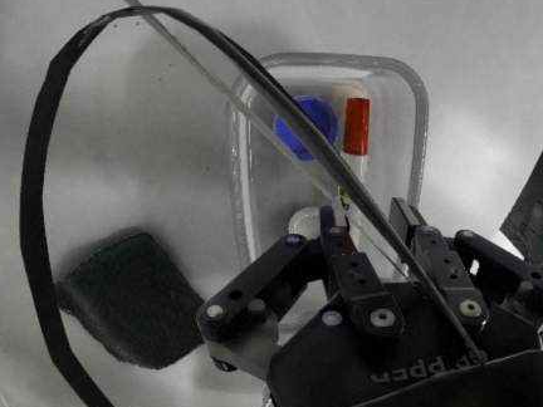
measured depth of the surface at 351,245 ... 0.11 m.
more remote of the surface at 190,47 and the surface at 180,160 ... The surface at 180,160.
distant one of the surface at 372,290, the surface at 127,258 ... The surface at 127,258.
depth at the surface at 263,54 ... 0.16 m.
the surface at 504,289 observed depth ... 0.08 m.
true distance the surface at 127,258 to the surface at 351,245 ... 0.17 m.
